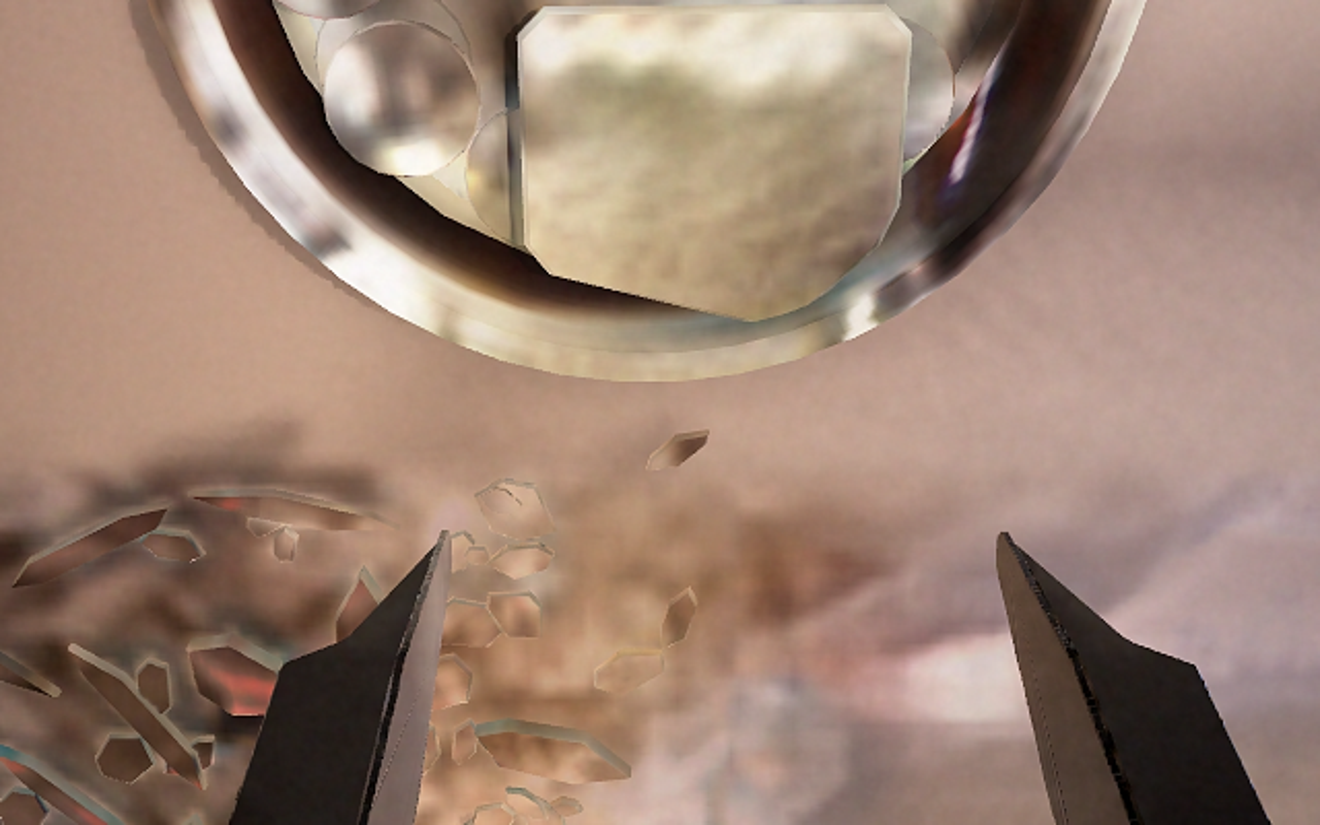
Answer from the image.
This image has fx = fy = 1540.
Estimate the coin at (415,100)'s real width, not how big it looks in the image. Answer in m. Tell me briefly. The estimated width of the coin at (415,100) is 0.024 m.
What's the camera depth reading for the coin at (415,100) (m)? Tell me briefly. Relative to the camera, the coin at (415,100) sits at a depth of 0.243 m.
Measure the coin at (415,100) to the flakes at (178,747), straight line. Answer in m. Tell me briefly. Between the coin at (415,100) and the flakes at (178,747), the distance is 0.150 m.
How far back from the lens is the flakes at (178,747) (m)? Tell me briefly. The flakes at (178,747) lies at roughly 0.315 m from the camera.
